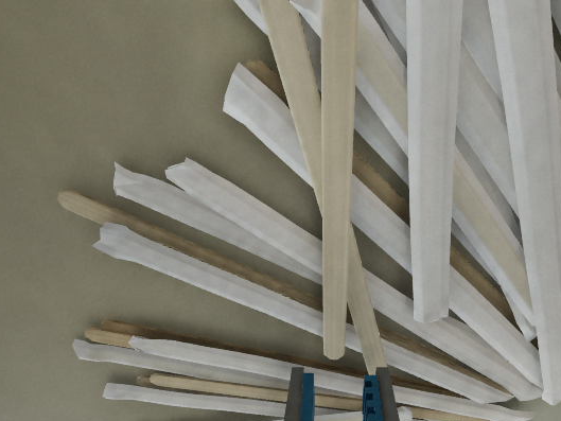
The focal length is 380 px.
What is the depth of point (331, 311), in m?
0.114
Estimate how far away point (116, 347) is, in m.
0.140
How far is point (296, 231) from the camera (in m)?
0.106
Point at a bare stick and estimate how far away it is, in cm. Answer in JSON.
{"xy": [342, 86], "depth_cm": 7.8}
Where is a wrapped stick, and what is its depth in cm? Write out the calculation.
Pixel: (492, 246)
Edges: (475, 249), (508, 226)
Span in pixels = sqrt((508 - 475)^2 + (249 - 226)^2) = 40 px
Physical span ≈ 1.0 cm
Distance = focal length * physical span / span in pixels = 380 * 1.0 / 40 = 9.5 cm
